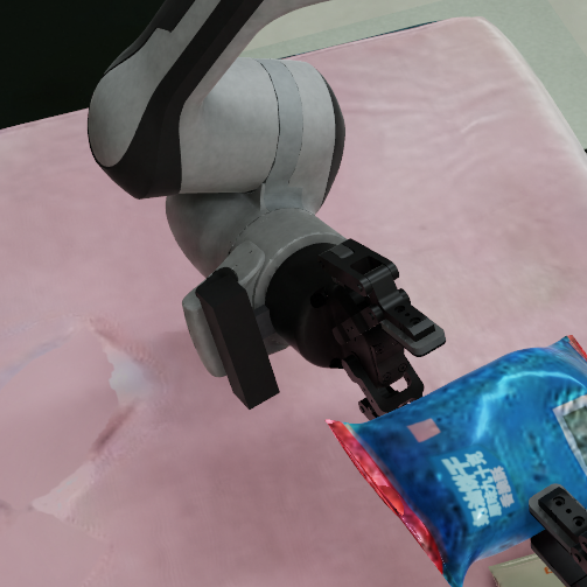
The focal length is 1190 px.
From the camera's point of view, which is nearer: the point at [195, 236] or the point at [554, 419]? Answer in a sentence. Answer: The point at [554, 419] is closest.
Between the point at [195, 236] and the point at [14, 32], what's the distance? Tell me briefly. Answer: About 1017 mm apart.
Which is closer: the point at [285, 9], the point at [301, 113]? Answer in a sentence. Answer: The point at [285, 9] is nearer.
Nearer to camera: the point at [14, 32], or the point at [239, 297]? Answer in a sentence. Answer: The point at [239, 297] is in front.
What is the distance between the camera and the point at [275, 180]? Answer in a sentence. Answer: The camera is 847 mm from the point at [275, 180].
